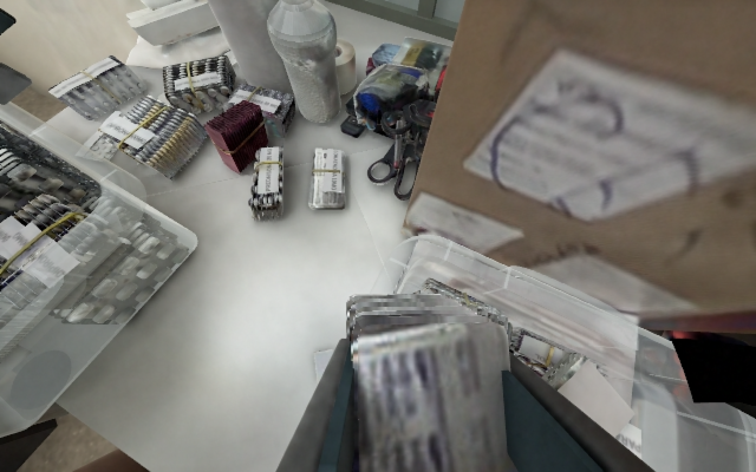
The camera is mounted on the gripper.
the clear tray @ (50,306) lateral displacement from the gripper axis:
235 mm to the left
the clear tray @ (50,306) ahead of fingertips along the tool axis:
74 mm
